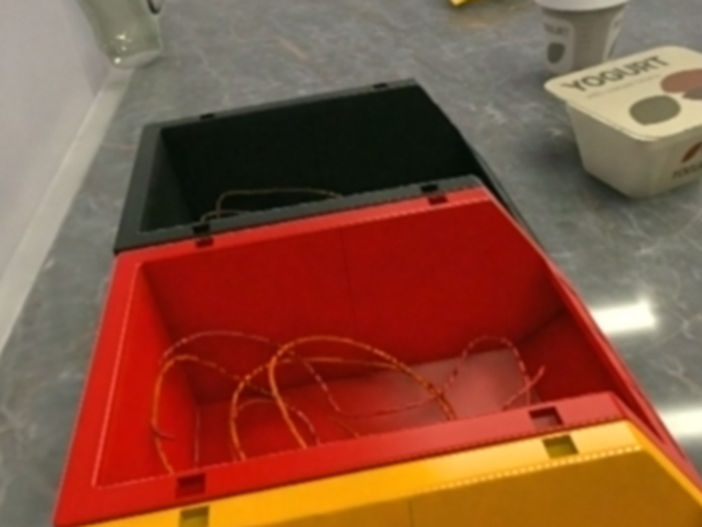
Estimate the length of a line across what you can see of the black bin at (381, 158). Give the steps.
Actual span ≈ 17.0 cm
Edges: (132, 164), (494, 173)
Span in the image = √((494 − 132)² + (173 − 164)²) = 362 px
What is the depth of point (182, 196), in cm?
36.1
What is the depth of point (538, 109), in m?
0.491
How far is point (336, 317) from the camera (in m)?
0.274
